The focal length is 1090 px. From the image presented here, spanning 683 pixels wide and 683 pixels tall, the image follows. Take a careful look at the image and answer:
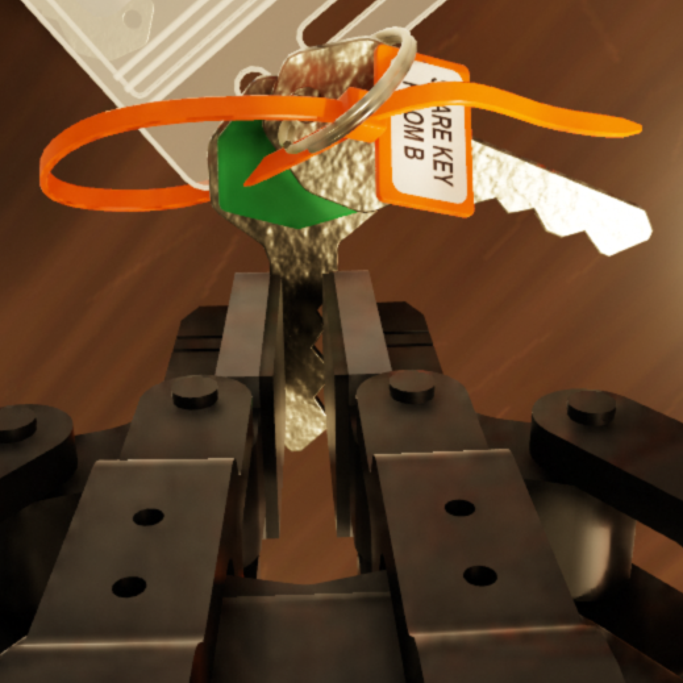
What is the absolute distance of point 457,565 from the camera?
81 mm

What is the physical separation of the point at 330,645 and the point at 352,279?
0.08 meters

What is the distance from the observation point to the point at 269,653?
0.265 ft

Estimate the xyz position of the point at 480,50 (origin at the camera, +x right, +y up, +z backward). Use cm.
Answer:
(3.4, 7.1, -26.5)

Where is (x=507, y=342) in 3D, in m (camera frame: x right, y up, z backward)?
(0.045, 0.000, -0.292)

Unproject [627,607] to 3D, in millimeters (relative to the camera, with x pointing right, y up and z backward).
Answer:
(30, -28, -114)

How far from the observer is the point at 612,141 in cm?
27.0

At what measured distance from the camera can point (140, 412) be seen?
11.4cm

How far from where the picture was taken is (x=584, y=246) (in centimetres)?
28.1

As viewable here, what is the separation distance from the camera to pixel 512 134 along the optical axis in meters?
0.27

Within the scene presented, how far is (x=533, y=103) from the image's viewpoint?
135 millimetres

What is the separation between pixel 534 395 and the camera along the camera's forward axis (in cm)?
29.7

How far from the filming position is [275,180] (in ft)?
0.48
